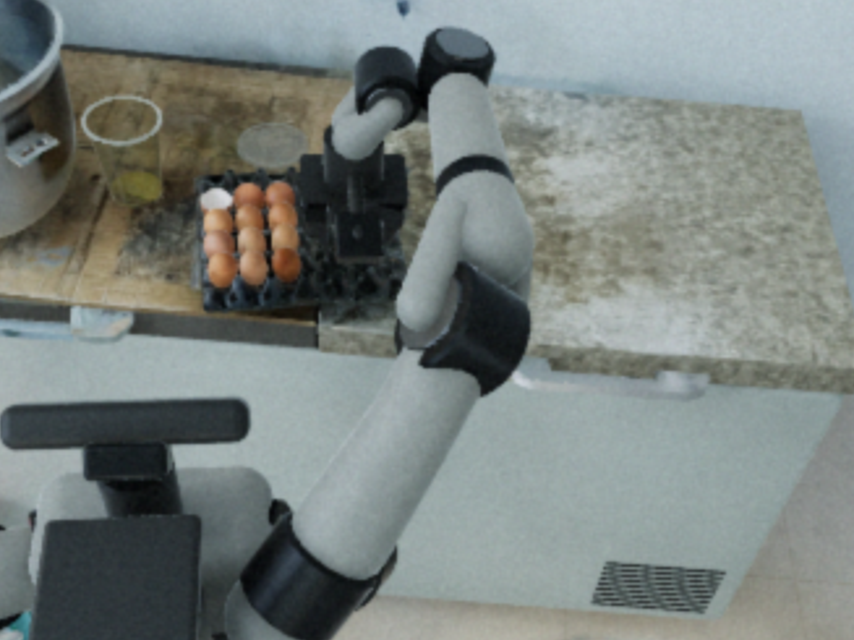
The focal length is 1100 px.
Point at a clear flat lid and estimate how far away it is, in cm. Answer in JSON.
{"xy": [272, 139], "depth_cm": 175.0}
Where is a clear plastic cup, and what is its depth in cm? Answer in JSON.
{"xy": [134, 176], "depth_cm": 157.2}
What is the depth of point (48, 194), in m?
1.483
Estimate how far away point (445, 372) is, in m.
0.788
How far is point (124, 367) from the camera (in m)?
1.619
